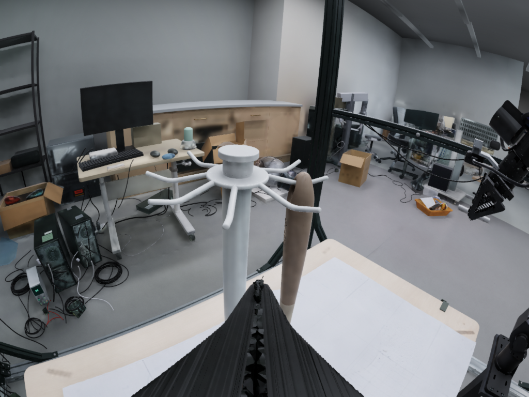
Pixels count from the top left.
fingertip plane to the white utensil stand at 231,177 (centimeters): 7.0
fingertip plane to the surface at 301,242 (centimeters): 7.6
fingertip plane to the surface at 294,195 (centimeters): 7.9
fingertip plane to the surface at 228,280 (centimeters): 7.6
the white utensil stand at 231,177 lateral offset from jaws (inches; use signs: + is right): -0.7
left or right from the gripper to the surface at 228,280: left
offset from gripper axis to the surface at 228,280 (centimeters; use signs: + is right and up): -2.7, -5.9
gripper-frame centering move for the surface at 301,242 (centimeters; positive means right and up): 2.6, -2.4
